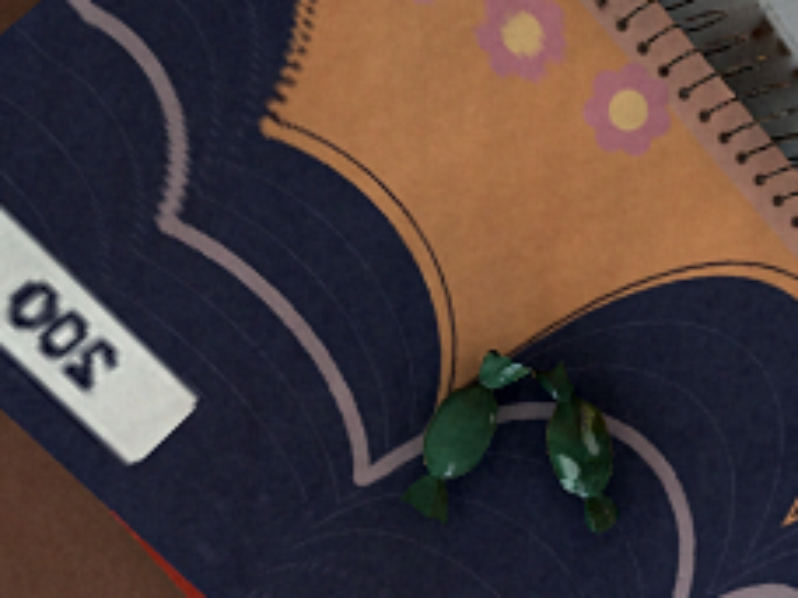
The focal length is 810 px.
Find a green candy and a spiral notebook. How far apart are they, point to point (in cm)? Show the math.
Green candy: at (446, 445), depth ≈ 21.3 cm
Spiral notebook: at (274, 281), depth ≈ 21.5 cm
Gap in the image plane ≈ 6.3 cm
Depth gap = 21.5 - 21.3 = 0.2 cm
Straight-line distance = √(gap in the image plane² + depth gap²) = √(6.3² + 0.2²) = 6.3 cm
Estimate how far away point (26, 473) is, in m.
0.26
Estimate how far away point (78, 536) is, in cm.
26.4
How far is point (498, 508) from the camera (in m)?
0.23
